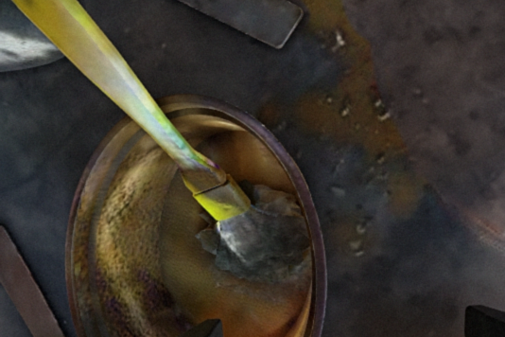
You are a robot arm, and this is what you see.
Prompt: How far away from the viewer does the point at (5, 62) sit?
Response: 208 mm

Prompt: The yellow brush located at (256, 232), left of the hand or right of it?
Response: left

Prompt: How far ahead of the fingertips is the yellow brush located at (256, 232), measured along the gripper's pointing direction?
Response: 96 mm

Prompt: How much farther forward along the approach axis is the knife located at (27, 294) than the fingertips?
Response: 147 mm

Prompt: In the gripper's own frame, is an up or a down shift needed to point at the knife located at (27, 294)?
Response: down

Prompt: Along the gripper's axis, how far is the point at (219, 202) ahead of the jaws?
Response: 82 mm

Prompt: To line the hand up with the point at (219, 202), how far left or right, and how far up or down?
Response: left: 51 mm / up: 25 mm

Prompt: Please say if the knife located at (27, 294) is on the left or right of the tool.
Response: left

